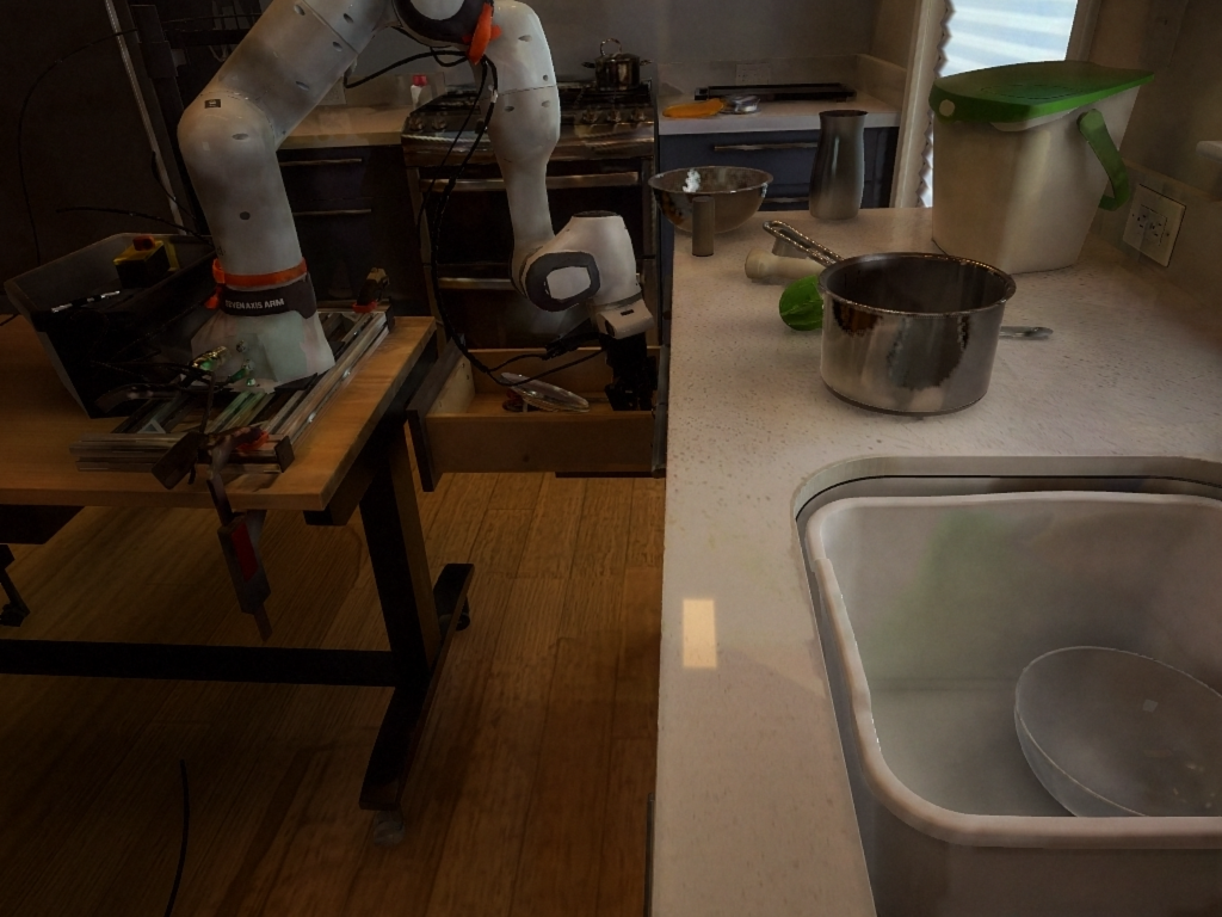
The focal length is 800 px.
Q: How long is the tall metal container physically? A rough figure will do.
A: 18 centimeters.
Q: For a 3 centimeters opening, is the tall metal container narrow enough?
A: No.
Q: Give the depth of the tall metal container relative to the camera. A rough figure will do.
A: 126 centimeters.
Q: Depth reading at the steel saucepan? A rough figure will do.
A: 70 centimeters.
